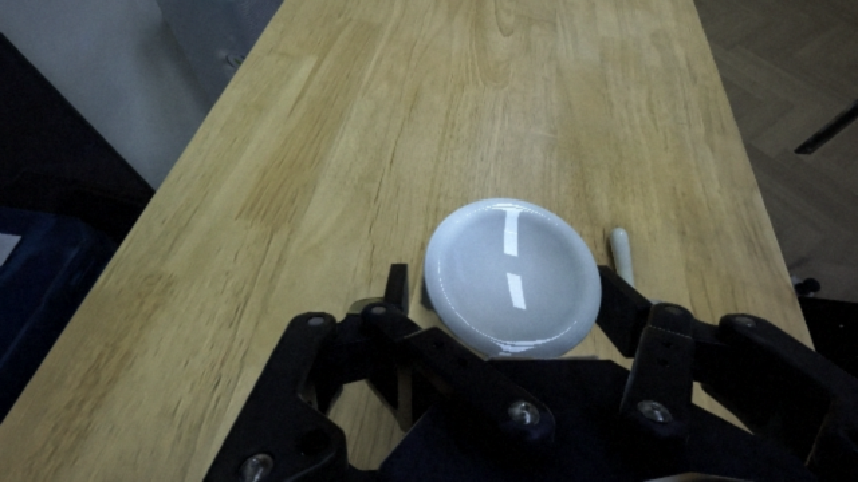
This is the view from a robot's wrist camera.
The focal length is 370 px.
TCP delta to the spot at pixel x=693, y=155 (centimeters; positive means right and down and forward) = [+22.8, -3.0, +20.2]
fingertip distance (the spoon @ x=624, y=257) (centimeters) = 16.1
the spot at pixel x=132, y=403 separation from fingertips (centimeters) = 23.0
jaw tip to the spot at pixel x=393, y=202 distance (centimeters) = 15.3
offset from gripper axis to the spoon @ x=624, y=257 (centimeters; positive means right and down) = [+12.0, +3.4]
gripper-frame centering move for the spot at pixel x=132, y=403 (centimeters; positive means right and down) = [-20.9, +9.4]
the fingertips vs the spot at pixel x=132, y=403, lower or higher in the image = higher
